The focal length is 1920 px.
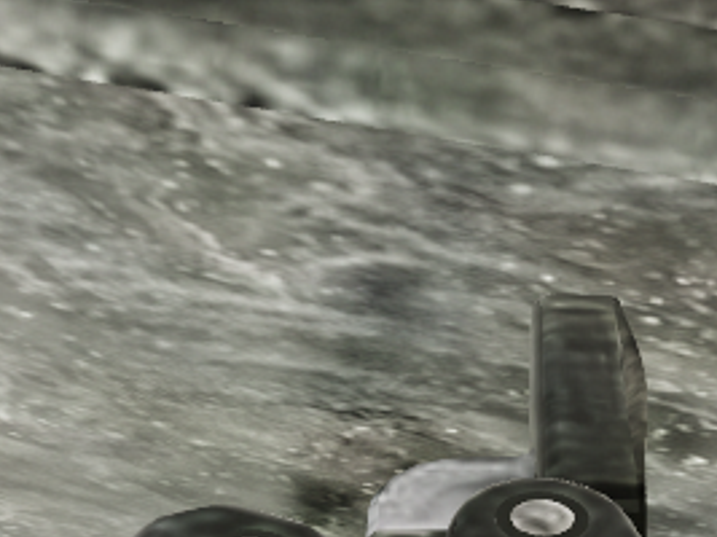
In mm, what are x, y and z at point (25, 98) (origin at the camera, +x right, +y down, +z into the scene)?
(-41, -21, 235)

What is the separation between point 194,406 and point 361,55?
10.9 centimetres

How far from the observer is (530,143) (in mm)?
219

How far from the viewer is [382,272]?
0.26 metres

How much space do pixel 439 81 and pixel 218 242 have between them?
0.174ft

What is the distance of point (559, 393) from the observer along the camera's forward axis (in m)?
0.14

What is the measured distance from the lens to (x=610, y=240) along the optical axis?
0.23 metres

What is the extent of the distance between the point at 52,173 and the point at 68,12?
0.111 ft

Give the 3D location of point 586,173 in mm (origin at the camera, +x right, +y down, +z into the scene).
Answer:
(27, -11, 222)

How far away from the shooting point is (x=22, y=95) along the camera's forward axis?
235 millimetres

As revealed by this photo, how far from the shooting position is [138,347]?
0.970 ft

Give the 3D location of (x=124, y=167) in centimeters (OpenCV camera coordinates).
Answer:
(-3.0, -1.3, 24.5)

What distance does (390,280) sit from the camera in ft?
0.84

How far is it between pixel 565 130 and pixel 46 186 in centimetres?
7.5

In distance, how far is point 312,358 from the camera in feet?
0.94

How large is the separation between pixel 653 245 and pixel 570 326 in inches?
3.21

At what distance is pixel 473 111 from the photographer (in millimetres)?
218
